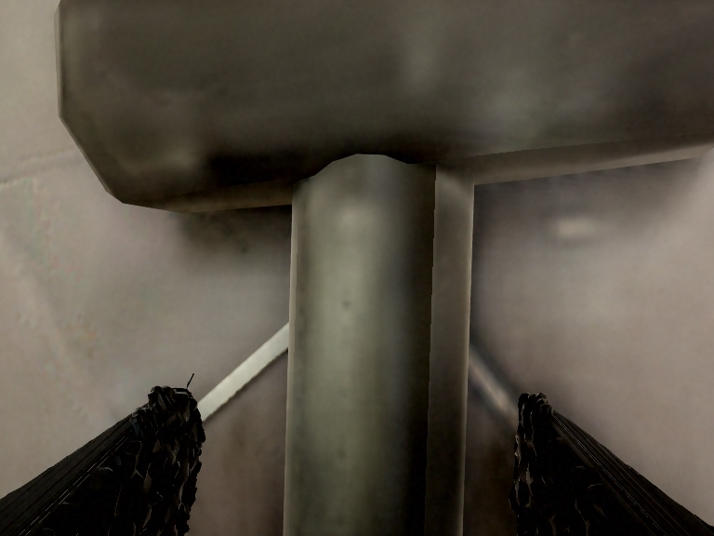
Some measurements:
What depth does the camera see the spot at (x=206, y=341) at in millimeters?
Around 123 millimetres
Find the distance between the white strip @ (x=208, y=400) and the spot at (x=422, y=339). (Unit: millimeters)
Around 59 millimetres
Estimate depth: the white strip @ (x=208, y=400). (Unit: millimeters)
Around 120 millimetres
checking depth order, the spot at (x=335, y=392) or the spot at (x=565, y=324) nearer the camera?
The spot at (x=335, y=392)
depth of the spot at (x=264, y=235)
(Unit: millimeters)
Around 119 millimetres
What's the z-distance of the spot at (x=699, y=236) from the camera in millimeters?
Around 96 millimetres
